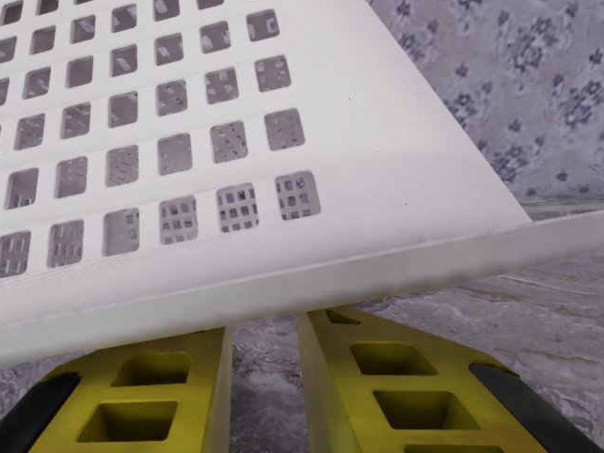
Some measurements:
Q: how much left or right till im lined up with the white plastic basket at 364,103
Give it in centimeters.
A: right by 2 cm
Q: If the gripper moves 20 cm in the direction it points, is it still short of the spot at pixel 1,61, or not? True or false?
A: false
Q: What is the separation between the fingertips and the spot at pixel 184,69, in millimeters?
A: 57 mm
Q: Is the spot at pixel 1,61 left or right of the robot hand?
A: left
